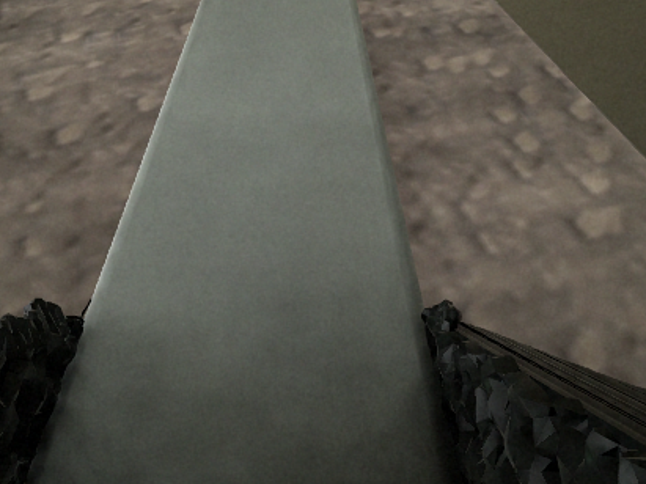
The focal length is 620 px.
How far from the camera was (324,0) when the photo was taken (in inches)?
6.01

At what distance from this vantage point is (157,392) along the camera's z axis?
65 mm

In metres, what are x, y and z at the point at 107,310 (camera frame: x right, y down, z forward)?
(-0.026, 0.008, 0.073)

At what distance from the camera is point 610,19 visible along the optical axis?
0.761 metres

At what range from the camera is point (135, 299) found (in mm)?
74

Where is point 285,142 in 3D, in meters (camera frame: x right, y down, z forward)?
(-0.006, -0.017, 0.101)

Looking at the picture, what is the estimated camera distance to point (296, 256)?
3.17 inches

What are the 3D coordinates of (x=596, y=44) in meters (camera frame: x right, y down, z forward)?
(0.349, -0.254, 0.786)

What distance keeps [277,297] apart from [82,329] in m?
0.023

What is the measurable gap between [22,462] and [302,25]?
0.109 metres

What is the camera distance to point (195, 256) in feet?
0.262

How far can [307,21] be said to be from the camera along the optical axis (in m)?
0.142

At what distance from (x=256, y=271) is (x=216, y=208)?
0.014 meters

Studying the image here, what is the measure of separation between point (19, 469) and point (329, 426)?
0.107ft

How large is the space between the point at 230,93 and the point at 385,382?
0.224 feet

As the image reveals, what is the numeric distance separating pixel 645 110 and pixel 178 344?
994 mm

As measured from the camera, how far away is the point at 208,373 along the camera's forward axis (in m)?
0.066

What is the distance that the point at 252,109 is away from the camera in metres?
0.110
